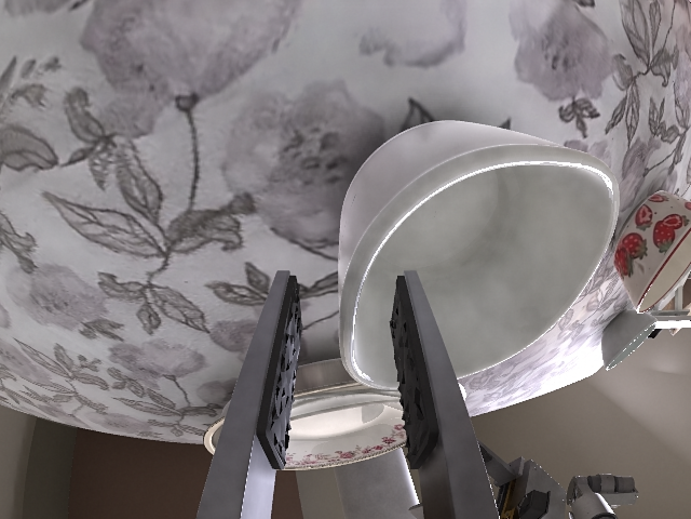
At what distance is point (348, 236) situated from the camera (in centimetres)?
8.8

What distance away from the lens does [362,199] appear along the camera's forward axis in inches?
3.42

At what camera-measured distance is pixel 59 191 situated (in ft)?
0.312

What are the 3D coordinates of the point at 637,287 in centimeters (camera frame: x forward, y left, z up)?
(17.4, -23.4, -2.2)

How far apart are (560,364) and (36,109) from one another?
61.6 centimetres

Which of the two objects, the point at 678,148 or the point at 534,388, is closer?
the point at 678,148

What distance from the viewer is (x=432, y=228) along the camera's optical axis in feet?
0.473

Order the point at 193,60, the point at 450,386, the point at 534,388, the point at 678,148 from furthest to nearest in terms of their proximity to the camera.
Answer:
the point at 534,388 > the point at 678,148 > the point at 193,60 > the point at 450,386

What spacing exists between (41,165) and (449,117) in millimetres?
177

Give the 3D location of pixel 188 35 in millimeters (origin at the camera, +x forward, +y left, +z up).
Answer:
(76, 52, 74)

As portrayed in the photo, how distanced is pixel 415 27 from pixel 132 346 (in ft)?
0.752

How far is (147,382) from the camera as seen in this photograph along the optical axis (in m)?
0.196

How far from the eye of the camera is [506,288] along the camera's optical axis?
0.480 feet

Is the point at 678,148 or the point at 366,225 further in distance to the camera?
the point at 678,148

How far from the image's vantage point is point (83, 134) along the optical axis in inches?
3.35

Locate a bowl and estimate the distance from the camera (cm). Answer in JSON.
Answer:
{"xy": [620, 332], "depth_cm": 32.1}

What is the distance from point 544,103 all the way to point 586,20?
5.4 centimetres

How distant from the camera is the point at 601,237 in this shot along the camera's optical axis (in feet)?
0.309
